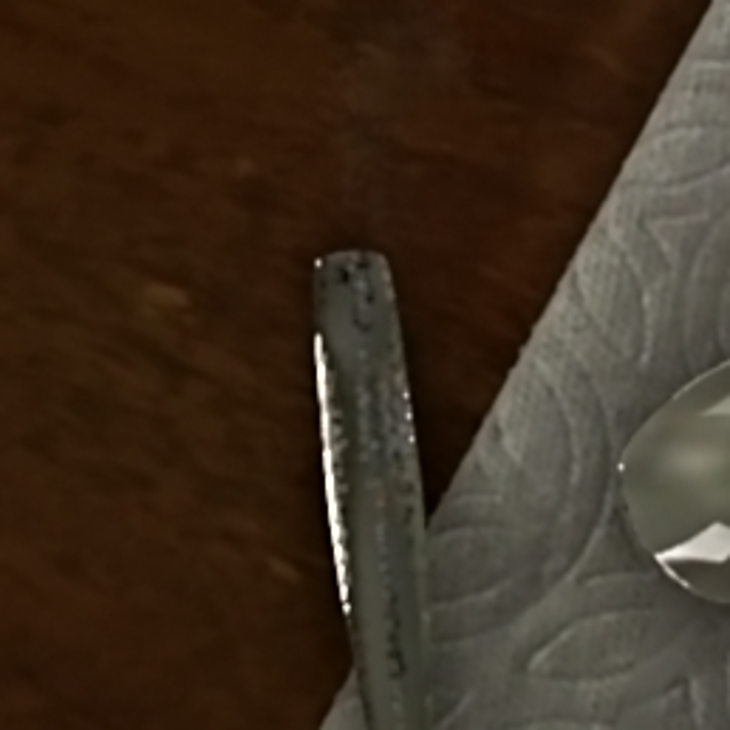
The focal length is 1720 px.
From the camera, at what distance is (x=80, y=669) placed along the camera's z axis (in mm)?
266

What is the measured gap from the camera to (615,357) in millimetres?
278

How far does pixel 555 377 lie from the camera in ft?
0.908

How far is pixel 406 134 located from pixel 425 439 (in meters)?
0.055

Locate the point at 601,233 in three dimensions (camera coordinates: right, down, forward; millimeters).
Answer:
(39, -22, 285)

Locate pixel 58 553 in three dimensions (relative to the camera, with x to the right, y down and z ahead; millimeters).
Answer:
(-48, 30, 272)

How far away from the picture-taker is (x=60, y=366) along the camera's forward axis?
28.3 centimetres

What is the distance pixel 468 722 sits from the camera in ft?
0.849

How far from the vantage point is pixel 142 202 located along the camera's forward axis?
0.292 m

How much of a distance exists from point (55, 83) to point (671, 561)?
5.37 inches

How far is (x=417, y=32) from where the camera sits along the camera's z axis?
301mm

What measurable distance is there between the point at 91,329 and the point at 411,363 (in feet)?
0.174

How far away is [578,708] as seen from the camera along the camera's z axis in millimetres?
259

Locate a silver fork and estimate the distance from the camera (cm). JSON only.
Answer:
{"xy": [363, 298], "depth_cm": 28.1}
